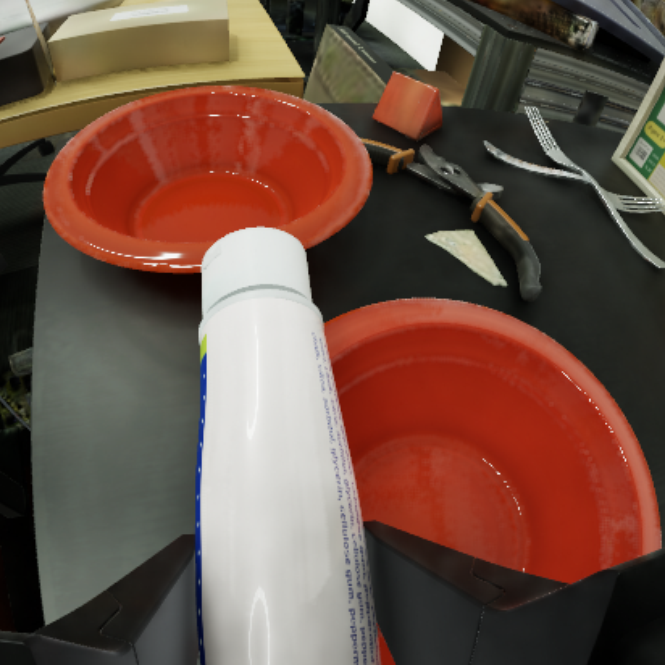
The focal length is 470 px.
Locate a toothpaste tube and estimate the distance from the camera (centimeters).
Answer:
[280,459], 8.4 centimeters

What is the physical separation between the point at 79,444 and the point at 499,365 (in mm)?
185

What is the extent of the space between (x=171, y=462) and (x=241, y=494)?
4.65 inches

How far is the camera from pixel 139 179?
10.59 inches

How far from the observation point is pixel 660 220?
15.03 inches

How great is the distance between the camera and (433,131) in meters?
0.370

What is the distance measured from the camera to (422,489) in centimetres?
19.1

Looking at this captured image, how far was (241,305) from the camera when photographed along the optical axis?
10.6cm

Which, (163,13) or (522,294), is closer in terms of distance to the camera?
(522,294)

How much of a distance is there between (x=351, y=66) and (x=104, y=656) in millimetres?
807

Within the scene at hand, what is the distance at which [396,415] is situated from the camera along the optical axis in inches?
7.78

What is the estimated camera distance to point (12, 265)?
1127 mm

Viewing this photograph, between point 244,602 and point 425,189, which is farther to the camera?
point 425,189

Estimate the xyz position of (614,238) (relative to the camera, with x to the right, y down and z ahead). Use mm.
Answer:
(234, -84, 338)

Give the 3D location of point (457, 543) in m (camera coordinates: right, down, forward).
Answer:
(0.056, 0.086, 0.179)

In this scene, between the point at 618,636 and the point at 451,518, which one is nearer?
the point at 618,636

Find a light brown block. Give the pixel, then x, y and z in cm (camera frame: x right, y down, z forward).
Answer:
[189, 42], at (-10.8, -25.0, 33.4)

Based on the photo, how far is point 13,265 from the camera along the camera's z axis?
3.699 ft

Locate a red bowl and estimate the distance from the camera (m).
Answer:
(183, 186), 0.285 m

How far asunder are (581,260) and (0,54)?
1.585 feet
